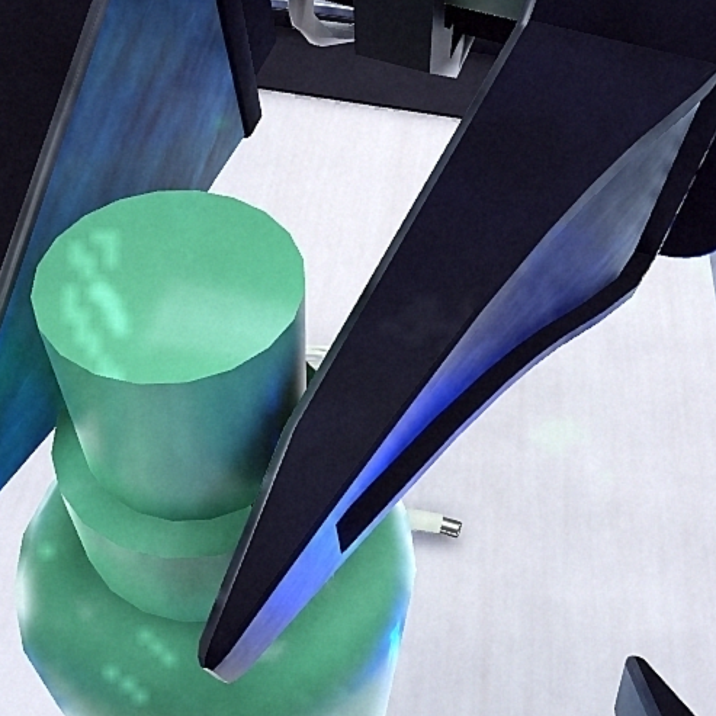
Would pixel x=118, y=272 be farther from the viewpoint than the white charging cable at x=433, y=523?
no
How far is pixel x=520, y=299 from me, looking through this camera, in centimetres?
The camera is 8.5 cm from pixel x=520, y=299.
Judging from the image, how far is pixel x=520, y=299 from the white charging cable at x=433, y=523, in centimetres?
Best guess: 22.6 cm.
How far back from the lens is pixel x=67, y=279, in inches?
About 2.6 in.
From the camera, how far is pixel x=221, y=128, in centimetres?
Approximately 11.7 cm.
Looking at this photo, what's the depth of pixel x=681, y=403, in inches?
13.7 in from the camera.
